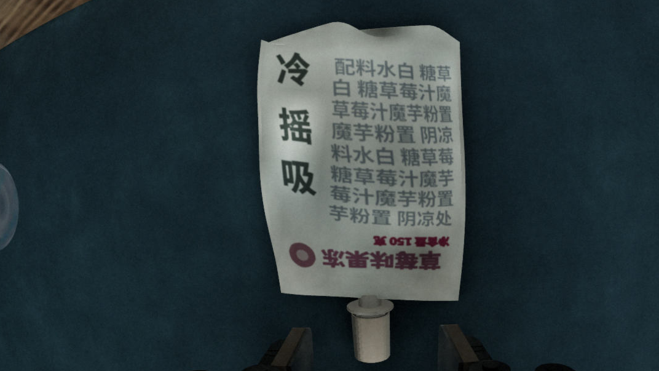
Prompt: Sideways adjustment for the white spout pouch at pixel (356, 105) in inches? Tell me briefly.
Response: About 0.3 inches left.

Prompt: Measure the gap from the fingertips to the spot at (186, 136). Use inches. Tell me briefly.
Response: The spot at (186, 136) is 5.0 inches away.

Prompt: How far forward must the end effector still travel before its fingertips draw level with the white spout pouch at pixel (356, 105) in inches? Tell me briefly.
Response: Approx. 0.3 inches.

Prompt: Measure how far the white spout pouch at pixel (356, 105) sits above or below the gripper's centerline in the wrist view. Use inches. Tell me briefly.
Response: I'd say 3.7 inches up.

